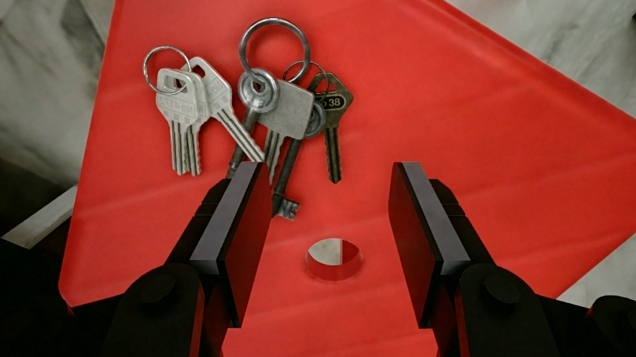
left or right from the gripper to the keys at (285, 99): left
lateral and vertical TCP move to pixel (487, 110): right: 70 mm, up: 6 mm
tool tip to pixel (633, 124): 147 mm
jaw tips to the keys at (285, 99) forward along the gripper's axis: 45 mm
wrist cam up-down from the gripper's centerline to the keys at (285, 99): up: 14 mm
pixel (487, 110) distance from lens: 131 mm
